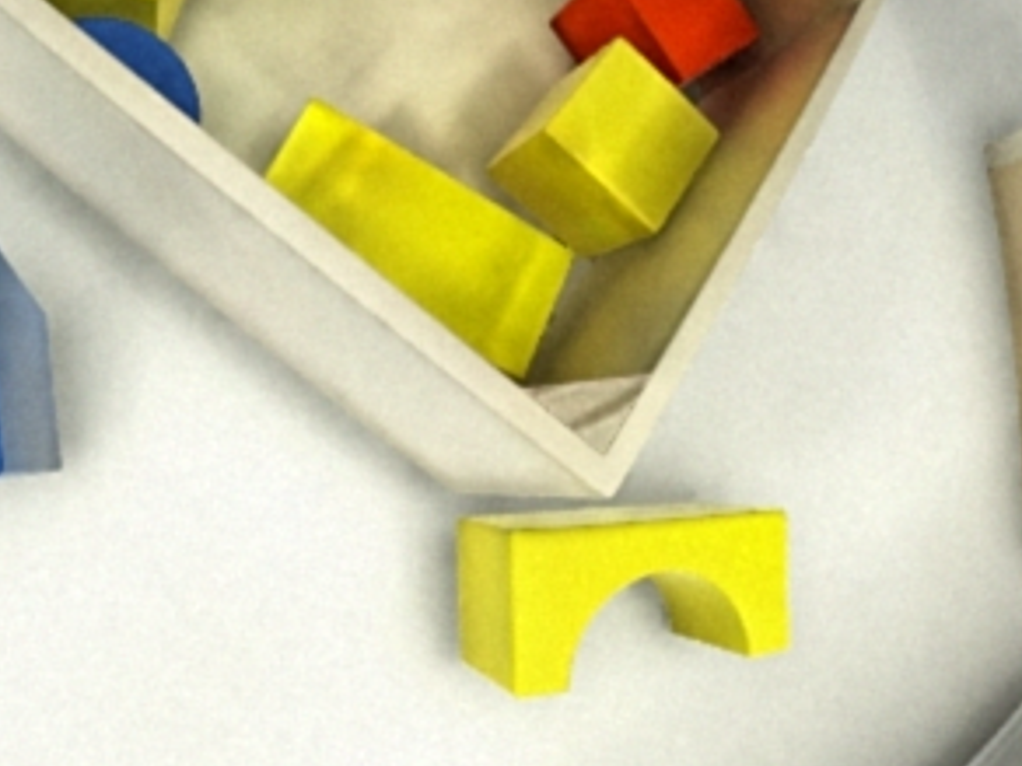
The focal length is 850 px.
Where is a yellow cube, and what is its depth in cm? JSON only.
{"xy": [610, 117], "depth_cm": 15.7}
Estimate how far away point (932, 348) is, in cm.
23.4
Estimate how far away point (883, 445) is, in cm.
21.9
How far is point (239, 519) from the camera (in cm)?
15.0
